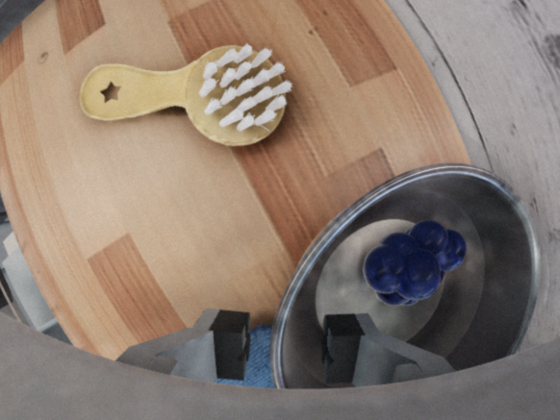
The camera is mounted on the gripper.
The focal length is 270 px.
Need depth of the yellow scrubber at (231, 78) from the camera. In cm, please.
8.1
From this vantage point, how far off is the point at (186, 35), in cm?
10.4
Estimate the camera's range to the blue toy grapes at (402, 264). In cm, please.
8.9
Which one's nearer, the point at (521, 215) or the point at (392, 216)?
point at (521, 215)
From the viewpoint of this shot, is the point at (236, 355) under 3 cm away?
No.
